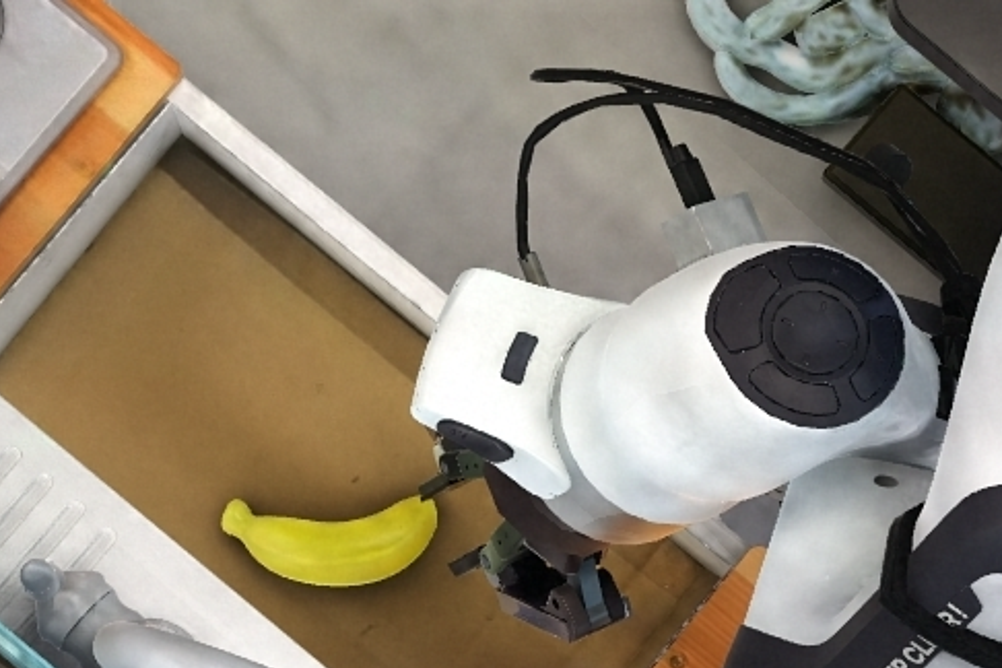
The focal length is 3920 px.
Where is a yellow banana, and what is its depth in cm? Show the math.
Location: (304, 557)
Endpoints: (243, 543), (430, 539)
Size in the image = sqrt((430 - 243)**2 + (543 - 539)**2) = 187 px
Real size ~ 8.5 cm
Depth = focal length * real size / size in the image = 3920 * 8.5 / 187 = 178.2 cm
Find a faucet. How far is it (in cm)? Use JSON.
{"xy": [132, 662], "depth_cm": 148.2}
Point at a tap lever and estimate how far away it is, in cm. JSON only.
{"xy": [58, 586], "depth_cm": 163.1}
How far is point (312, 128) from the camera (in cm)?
229.6
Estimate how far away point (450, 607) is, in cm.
178.9
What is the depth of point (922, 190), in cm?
226.1
